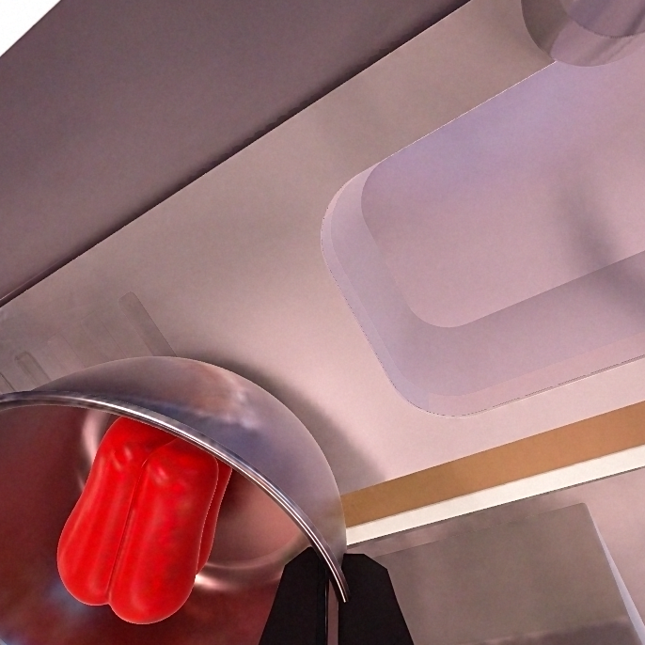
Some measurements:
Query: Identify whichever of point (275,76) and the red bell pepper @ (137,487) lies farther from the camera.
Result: The red bell pepper @ (137,487)
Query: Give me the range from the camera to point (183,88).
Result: ~7.3 cm
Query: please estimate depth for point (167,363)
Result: ~12.9 cm
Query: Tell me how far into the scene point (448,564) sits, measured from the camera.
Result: ~55.1 cm
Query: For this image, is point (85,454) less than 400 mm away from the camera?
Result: Yes
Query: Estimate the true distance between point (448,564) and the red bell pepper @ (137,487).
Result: ~52.4 cm
